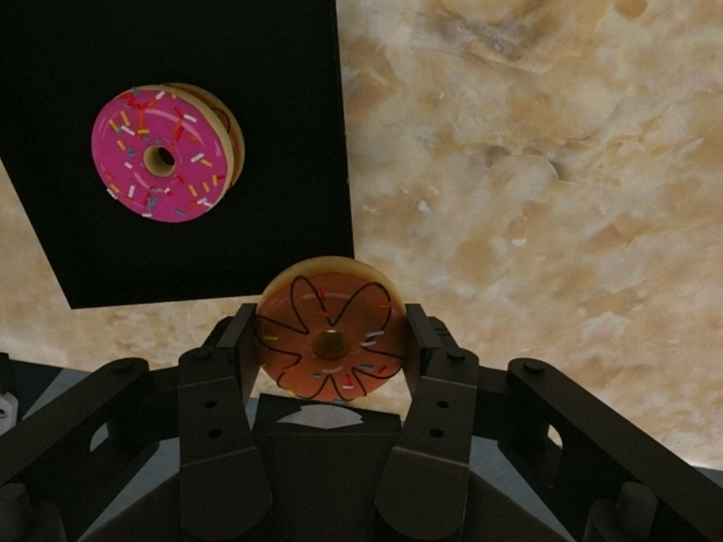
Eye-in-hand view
The orange mini donut at <280, 347> appears at a camera distance of 13.6 centimeters.
Of the pink mini donut at <173, 122> and the spot at <139, 395>, nearest the camera position is the spot at <139, 395>.
Relative to the camera, the spot at <483, 272> sits at a depth of 41.9 centimeters.
The z-distance from the camera to the spot at <154, 360> is 45.0 centimeters.
In the depth comparison of the spot at <458, 448> and the spot at <325, 26>, the closer one is the spot at <458, 448>.
